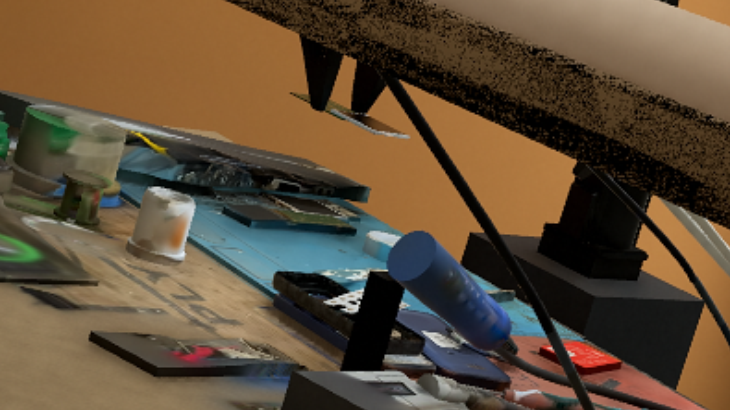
the blue tool handle located at x=474, y=303 camera depth = 1.1 m
d_depth(the spot at x=527, y=233, the spot at x=185, y=124) = 0.4 m
distance camera to the spot at x=108, y=161 = 1.3 m
the green spool located at x=87, y=205 z-depth = 1.3 m
distance from camera to the spot at x=407, y=189 = 2.2 m
the spot at x=695, y=246 z-depth = 2.7 m
the spot at x=41, y=192 z distance from camera = 1.3 m
3D distance between the blue tool handle located at x=474, y=303 and the spot at x=108, y=161 = 0.3 m
